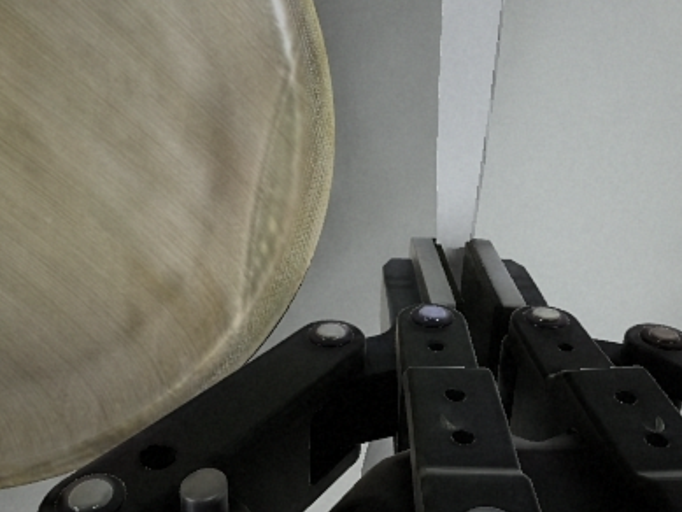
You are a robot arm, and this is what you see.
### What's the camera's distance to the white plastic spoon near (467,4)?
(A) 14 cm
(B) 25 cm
(A)

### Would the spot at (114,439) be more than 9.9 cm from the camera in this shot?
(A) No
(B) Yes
(B)

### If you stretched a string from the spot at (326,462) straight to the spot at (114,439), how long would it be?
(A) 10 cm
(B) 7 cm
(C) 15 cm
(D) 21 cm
(C)

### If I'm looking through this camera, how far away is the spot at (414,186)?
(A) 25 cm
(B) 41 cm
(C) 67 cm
(A)

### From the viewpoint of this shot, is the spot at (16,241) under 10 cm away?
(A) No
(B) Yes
(A)

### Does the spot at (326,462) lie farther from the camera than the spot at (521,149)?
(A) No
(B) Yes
(A)

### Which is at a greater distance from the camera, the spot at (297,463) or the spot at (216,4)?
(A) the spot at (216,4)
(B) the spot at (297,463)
(A)

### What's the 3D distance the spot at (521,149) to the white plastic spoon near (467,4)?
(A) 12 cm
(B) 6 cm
(A)

